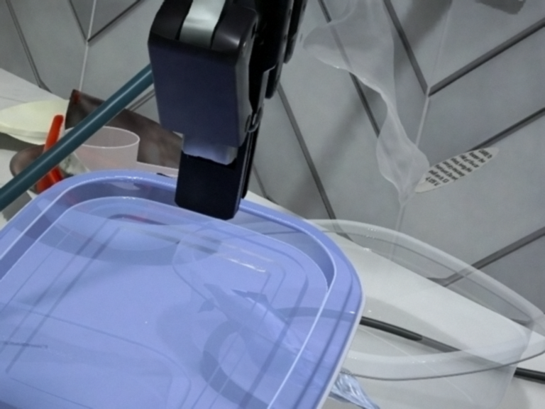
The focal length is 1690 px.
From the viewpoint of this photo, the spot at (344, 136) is 106.6 centimetres away.
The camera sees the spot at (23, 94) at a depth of 123.2 centimetres.
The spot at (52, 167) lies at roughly 79.4 centimetres from the camera.
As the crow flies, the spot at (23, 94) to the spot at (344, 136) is 28.3 centimetres.
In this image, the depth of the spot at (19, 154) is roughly 100.4 centimetres.
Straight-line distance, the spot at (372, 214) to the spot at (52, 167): 31.3 centimetres.
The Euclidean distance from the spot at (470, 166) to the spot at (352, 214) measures 11.9 centimetres.
